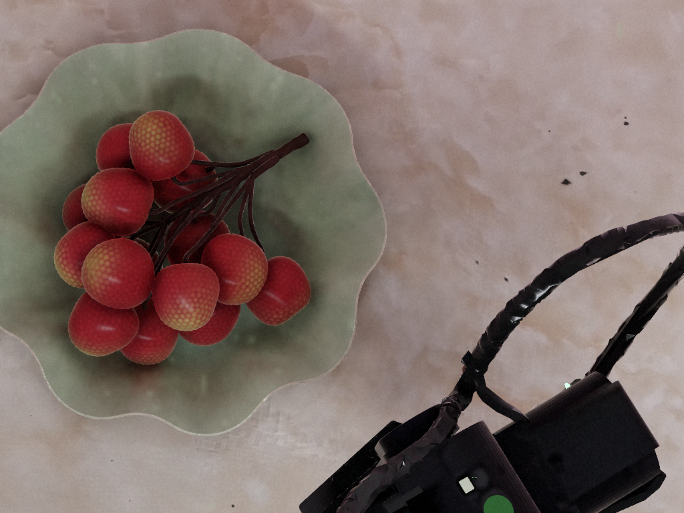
What's the depth of the spot at (x=250, y=340) in this frame? Give it in feet. No need to be exact.
5ft
Estimate the distance from the camera to the spot at (x=262, y=407). Give it in feet. No need to be exact.
5ft
what depth is the spot at (x=140, y=201) at
Give it in feet. No need to be exact.
5ft
What's the distance from my viewpoint to the spot at (x=389, y=392)? Give it in feet. No need to be exact.
5ft
Depth to the spot at (x=65, y=358), please. Give it in feet. No need to be exact.
5ft
Please verify whether the lens is less than 12ft from the spot at (x=383, y=386). Answer yes or no.
Yes
Report the depth value at the spot at (x=91, y=425). Give it in feet. No need to be exact.
5ft
